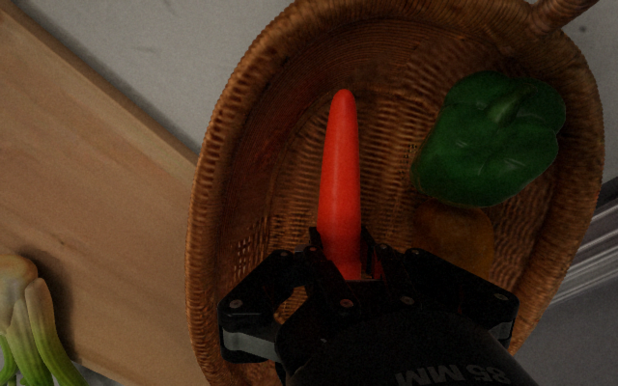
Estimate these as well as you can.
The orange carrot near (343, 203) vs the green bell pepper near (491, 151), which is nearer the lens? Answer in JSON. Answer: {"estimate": "green bell pepper"}
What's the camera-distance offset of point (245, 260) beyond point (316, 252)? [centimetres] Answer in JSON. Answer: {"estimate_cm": 6.9}
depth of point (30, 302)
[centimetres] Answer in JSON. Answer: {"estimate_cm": 25.4}
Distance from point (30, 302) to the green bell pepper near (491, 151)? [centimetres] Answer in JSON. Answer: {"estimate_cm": 41.8}
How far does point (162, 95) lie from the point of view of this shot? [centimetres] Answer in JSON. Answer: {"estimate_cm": 21.3}
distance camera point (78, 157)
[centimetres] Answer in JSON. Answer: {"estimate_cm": 21.8}
